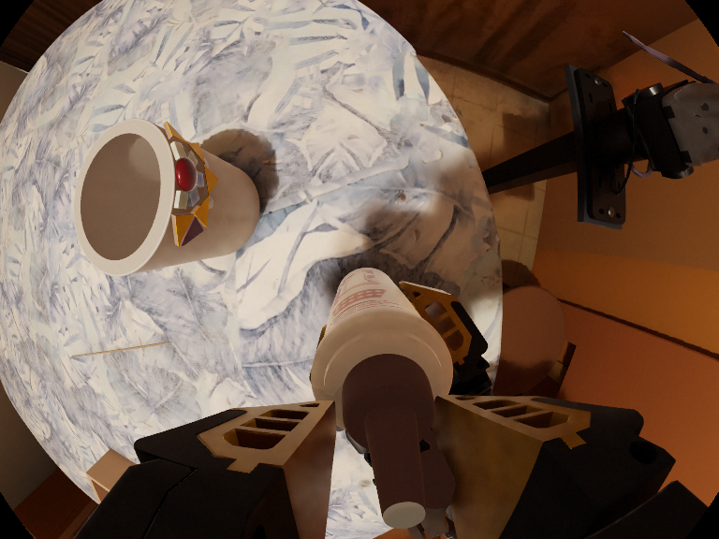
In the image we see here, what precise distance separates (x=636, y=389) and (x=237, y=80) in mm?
904

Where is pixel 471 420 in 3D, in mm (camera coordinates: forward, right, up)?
(62, 28, -38)

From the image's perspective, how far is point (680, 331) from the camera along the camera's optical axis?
0.345 meters

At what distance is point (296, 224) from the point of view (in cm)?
27.6

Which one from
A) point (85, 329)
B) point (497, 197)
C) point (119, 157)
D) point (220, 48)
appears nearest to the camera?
point (119, 157)

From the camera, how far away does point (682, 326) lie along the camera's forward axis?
13.50 inches

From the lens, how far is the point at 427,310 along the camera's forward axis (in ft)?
0.672

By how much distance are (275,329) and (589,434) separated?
0.287 metres

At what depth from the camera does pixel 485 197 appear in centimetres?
27.5

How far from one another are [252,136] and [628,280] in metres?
0.887

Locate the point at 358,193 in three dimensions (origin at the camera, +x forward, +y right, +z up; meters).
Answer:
(0.273, -0.001, 0.073)

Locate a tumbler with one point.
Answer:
(167, 221)

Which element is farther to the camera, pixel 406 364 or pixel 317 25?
pixel 317 25

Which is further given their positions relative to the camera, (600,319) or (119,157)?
(600,319)

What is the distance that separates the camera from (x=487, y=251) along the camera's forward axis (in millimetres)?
282

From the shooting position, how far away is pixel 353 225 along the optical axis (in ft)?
0.909

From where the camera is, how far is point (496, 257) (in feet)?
0.929

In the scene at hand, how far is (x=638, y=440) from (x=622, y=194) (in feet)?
1.237
